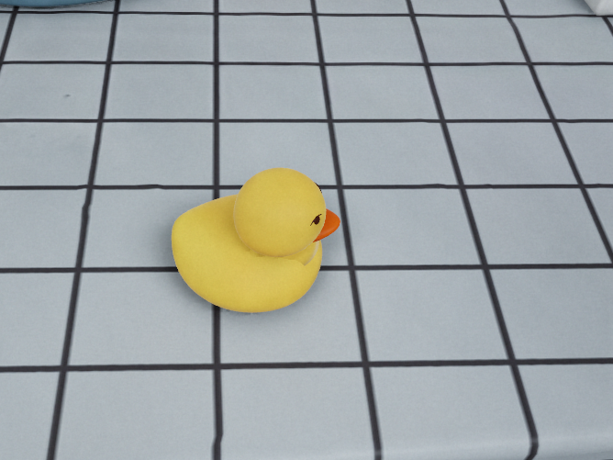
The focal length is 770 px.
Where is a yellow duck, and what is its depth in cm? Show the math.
Location: (271, 252)
Opposite edges: (188, 285), (328, 209)
Size in pixels = √((328 - 188)² + (285 - 209)²) = 159 px
True size ≈ 5.1 cm
Depth = focal length · true size / size in pixels = 770 · 5.1 / 159 = 24.7 cm
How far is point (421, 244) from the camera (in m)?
0.276
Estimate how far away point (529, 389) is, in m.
0.239
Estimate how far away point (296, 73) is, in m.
0.338
